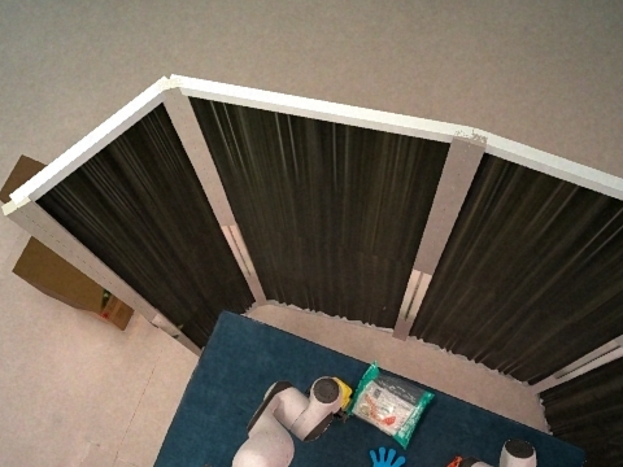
### Give the range difference of the spot at x=321, y=432 relative to the spot at x=303, y=114. Tell me briefly.
The spot at x=321, y=432 is 1.6 feet farther back.

### What's the range from the camera to the spot at x=353, y=398? Tell me briefly.
The camera is 7.3 feet from the spot at x=353, y=398.

### how much behind the spot at x=356, y=114 is the spot at x=265, y=458
Tell me briefly.
0.7 feet, approximately.

### The spot at x=545, y=169 — depth? Tell me briefly.
Roughly 4.4 feet.

### distance from camera to the spot at x=561, y=161? Tell me briefly.
Depth: 4.4 feet.

### From the spot at x=356, y=114, how far is the spot at x=545, y=169? Tell me briefly.
About 1.2 feet.

